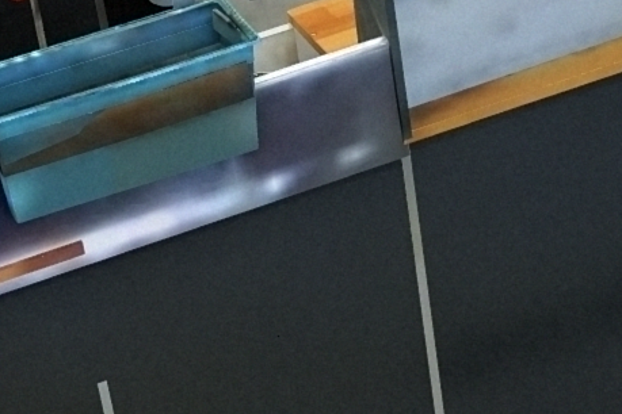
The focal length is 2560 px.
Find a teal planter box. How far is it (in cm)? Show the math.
Pixel: (156, 83)
Opposite edges: (99, 31), (146, 183)
Apparent size = √((146 − 99)² + (183 − 31)²) = 159 px
True size ≈ 14.6 cm
Depth = focal length × true size / apparent size = 2560 × 14.6 / 159 = 235.1 cm
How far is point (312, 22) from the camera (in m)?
2.63
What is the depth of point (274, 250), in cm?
245.3
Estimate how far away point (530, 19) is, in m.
2.46
